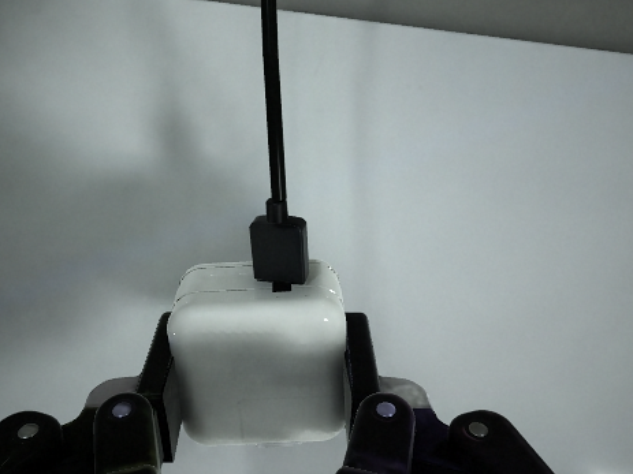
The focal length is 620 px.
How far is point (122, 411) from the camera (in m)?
0.13
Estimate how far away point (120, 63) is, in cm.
23.7
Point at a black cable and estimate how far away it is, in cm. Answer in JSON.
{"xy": [272, 135], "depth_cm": 14.7}
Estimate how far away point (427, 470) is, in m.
0.13
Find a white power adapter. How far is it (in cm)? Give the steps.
Location: (287, 338)
Opposite edges: (173, 358), (345, 350)
Size in pixels = √((345 - 173)² + (358 - 350)²) = 172 px
Actual size ≈ 4.3 cm
Distance from the camera = focal length × actual size / size in pixels = 620 × 4.3 / 172 = 15.5 cm
